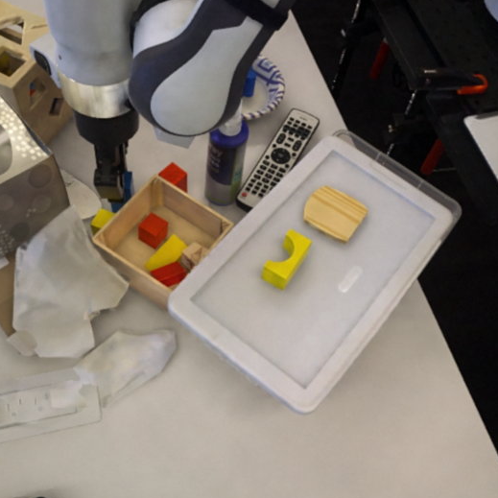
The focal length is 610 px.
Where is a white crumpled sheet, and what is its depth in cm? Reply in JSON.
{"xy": [55, 304], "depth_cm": 71.3}
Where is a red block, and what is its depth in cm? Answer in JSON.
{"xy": [156, 232], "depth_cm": 80.8}
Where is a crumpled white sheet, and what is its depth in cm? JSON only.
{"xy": [151, 349], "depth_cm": 75.8}
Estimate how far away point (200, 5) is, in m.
0.477
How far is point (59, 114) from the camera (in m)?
0.893
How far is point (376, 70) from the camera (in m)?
1.046
